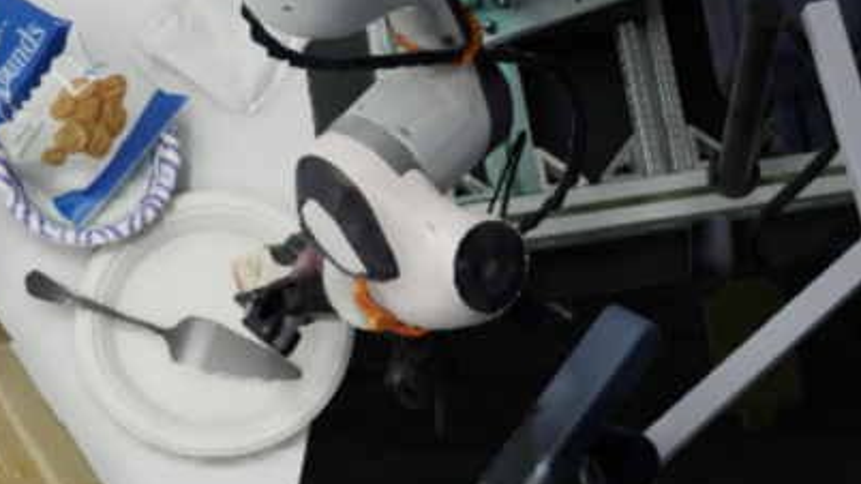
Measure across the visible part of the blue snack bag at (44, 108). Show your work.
Real span ~ 10.9 cm
Edges: (10, 162), (84, 47)
Apparent span = sqrt((84 - 10)**2 + (162 - 47)**2) = 137 px
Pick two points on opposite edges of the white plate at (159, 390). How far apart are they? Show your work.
Real span ~ 19.7 cm
Edges: (86, 378), (334, 392)
Apparent span = sqrt((334 - 86)**2 + (392 - 378)**2) = 248 px
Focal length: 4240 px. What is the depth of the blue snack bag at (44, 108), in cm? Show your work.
Depth = focal length * real span / apparent span = 4240 * 10.9 / 137 = 337.3 cm
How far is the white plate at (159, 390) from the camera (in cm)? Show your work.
Depth = focal length * real span / apparent span = 4240 * 19.7 / 248 = 336.8 cm
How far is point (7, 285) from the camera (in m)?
3.416
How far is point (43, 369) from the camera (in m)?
3.395
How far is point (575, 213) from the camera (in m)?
3.433
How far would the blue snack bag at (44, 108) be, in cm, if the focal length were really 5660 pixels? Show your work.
Depth = focal length * real span / apparent span = 5660 * 10.9 / 137 = 450.3 cm
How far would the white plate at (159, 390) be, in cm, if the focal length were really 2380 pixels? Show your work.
Depth = focal length * real span / apparent span = 2380 * 19.7 / 248 = 189.1 cm
